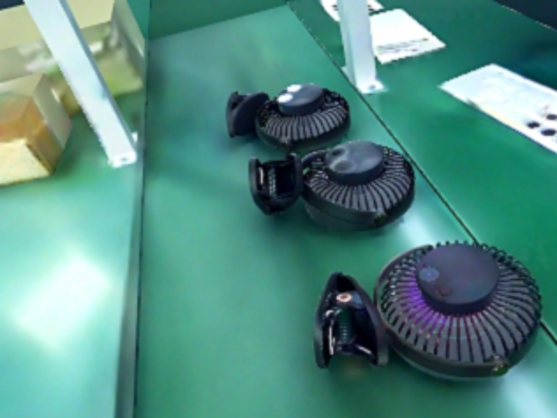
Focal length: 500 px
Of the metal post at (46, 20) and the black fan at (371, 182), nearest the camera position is the black fan.
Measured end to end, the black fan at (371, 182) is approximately 20.1cm.
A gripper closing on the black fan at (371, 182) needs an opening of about 10.6cm.
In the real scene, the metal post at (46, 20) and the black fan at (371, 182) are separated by 52.5cm, point to point.
